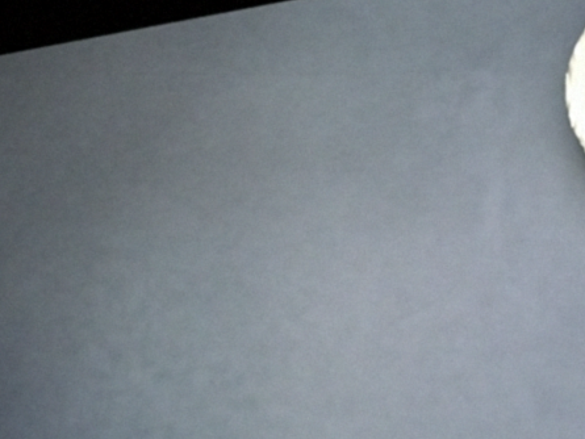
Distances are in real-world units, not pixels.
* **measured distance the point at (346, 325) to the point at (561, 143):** 0.140 m
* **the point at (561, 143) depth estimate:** 0.537 m
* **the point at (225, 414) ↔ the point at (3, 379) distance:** 0.119 m
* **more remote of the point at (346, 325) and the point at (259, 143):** the point at (259, 143)
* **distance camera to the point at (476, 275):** 0.499 m
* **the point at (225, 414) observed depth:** 0.486 m
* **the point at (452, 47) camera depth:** 0.605 m
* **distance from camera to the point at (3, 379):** 0.534 m
